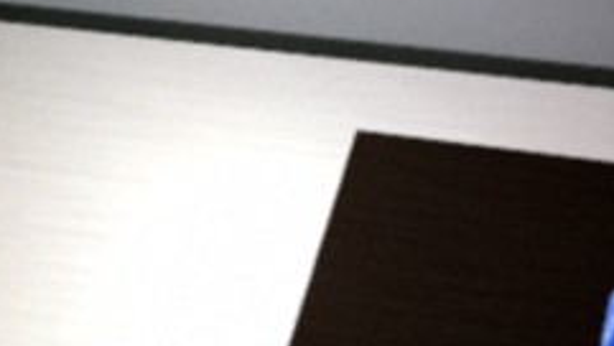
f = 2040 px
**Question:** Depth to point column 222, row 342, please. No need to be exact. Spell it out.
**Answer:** five hundred eight centimetres

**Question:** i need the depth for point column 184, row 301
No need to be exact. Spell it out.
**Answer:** five hundred seventeen centimetres

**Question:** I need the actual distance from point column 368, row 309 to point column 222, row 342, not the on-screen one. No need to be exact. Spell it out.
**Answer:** ninety-nine centimetres

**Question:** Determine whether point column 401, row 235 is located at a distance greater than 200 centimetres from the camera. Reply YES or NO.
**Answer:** YES

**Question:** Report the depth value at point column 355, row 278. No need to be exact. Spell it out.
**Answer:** four hundred twenty-one centimetres

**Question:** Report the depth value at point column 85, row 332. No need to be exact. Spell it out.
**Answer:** five hundred fifteen centimetres

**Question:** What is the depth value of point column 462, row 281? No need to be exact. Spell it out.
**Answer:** four hundred eighteen centimetres

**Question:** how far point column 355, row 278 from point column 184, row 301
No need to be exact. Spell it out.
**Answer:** one hundred five centimetres

